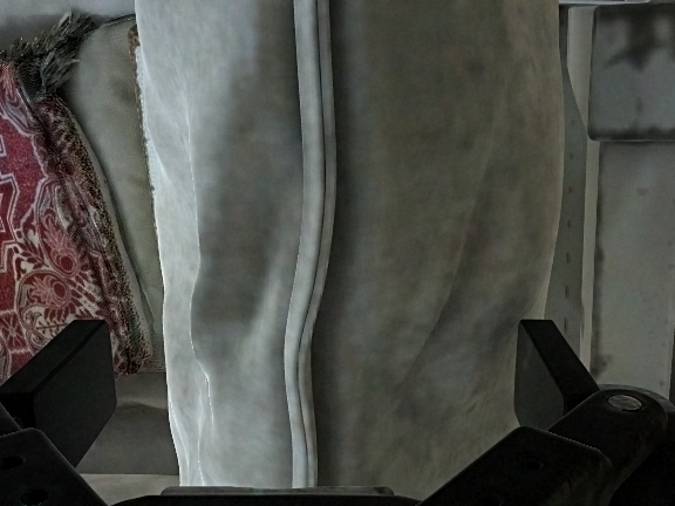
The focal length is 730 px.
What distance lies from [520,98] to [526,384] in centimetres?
5.7

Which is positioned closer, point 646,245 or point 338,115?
point 338,115

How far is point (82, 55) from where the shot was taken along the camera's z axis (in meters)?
0.733

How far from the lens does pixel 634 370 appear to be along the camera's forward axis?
0.189 m

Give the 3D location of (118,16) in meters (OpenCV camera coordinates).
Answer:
(-0.218, -0.236, 0.739)

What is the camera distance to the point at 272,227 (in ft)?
0.462

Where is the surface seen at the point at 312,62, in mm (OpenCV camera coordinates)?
(-4, -33, 125)

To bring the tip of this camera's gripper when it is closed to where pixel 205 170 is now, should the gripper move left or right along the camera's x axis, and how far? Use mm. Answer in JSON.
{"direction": "left", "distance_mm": 20}

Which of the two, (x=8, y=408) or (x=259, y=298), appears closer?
(x=8, y=408)

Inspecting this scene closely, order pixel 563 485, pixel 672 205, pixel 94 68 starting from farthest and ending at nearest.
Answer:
pixel 94 68, pixel 672 205, pixel 563 485

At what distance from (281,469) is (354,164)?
68 mm

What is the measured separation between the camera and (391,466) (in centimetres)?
15.9

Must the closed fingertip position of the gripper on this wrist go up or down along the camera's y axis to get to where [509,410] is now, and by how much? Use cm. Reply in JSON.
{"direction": "down", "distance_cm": 2.0}

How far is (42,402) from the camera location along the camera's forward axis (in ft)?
0.407

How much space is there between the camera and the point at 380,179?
0.128 meters

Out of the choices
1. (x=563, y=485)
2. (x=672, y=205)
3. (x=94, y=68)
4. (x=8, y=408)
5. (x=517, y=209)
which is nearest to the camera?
(x=563, y=485)

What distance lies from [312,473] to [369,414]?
0.053 ft

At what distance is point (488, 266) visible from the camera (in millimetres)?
146

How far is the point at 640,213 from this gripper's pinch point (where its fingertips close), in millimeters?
85

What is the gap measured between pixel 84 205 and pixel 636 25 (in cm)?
65.5

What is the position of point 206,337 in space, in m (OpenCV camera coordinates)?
(-0.027, 0.018, 0.154)

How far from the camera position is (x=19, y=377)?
12.6cm

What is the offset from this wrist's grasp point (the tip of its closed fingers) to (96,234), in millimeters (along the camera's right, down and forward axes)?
(-235, -38, 569)

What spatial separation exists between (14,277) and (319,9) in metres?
0.727

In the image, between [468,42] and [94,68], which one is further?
[94,68]

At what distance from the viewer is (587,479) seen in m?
0.084
